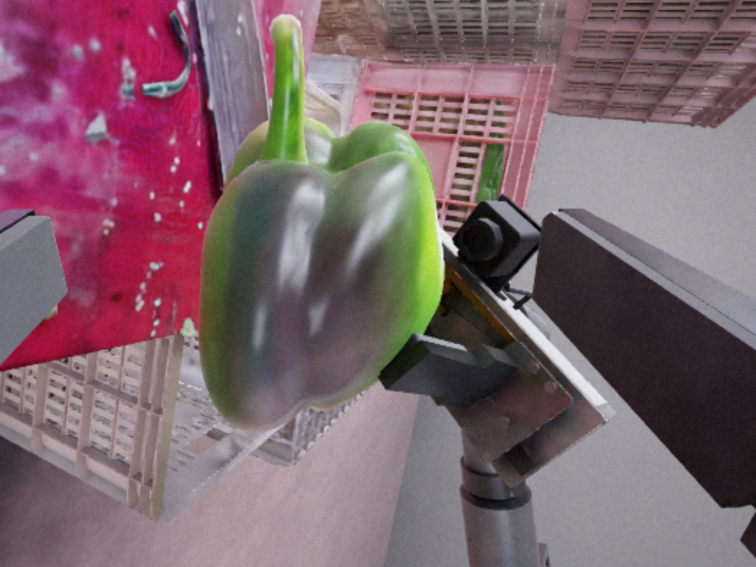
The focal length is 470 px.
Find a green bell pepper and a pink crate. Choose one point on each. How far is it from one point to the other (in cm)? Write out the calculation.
Green bell pepper: at (307, 258), depth ~ 9.2 cm
Pink crate: at (526, 128), depth ~ 67.1 cm
Gap in the image plane ~ 34.7 cm
Depth gap = 67.1 - 9.2 = 57.9 cm
Total distance = sqrt(gap in the image plane**2 + depth gap**2) = sqrt(34.7**2 + 57.9**2) = 67.5 cm
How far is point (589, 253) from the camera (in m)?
0.065
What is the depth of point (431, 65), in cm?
73.2
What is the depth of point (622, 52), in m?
0.697
